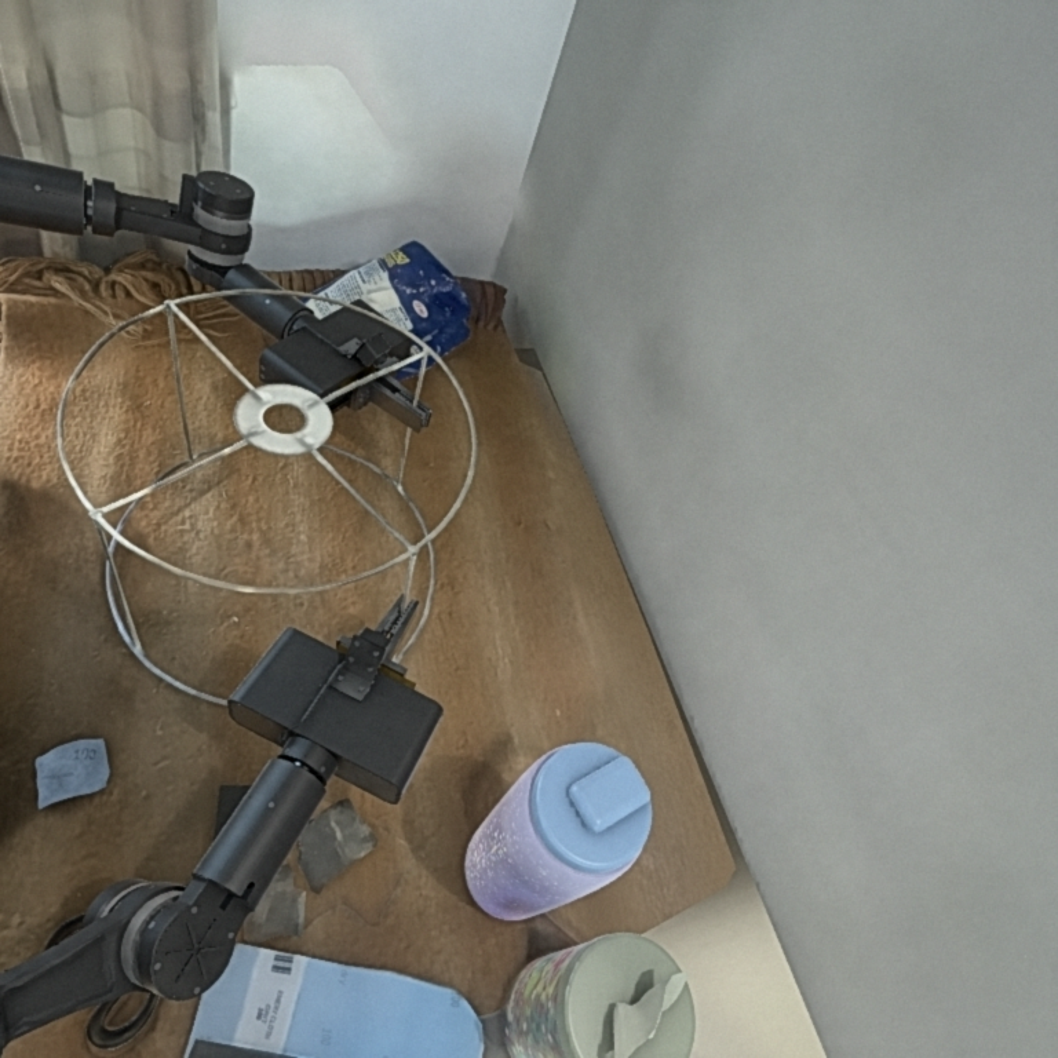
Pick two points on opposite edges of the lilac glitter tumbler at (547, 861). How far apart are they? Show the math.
Physical size ~ 8.3 cm
Opposite edges: (503, 797), (573, 899)
Size in the image = sqrt((573 - 503)**2 + (899 - 797)**2) = 124 px
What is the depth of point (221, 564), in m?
0.774
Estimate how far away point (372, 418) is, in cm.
93.9
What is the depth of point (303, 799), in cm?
53.1
